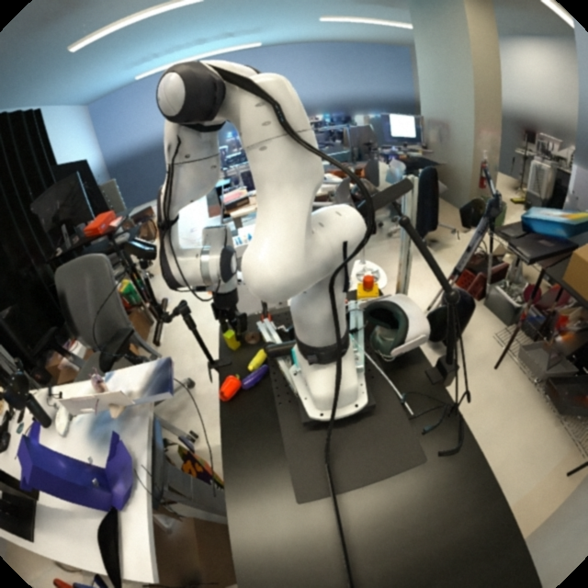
Can you tell me which is farther away, the purple folded stand at x=110, y=482 or point x=267, y=76?
Answer: The purple folded stand at x=110, y=482 is farther.
Estimate the distance between the camera and point x=460, y=311.
Answer: The camera is 127.8 cm from point x=460, y=311.
Can you tell how far the black tapering slab at x=109, y=533 is from the camera?
Answer: It's about 30.8 cm away.
Work out which of point x=534, y=310 and point x=322, y=285 is closer to the camera.
Answer: I'd say point x=322, y=285.
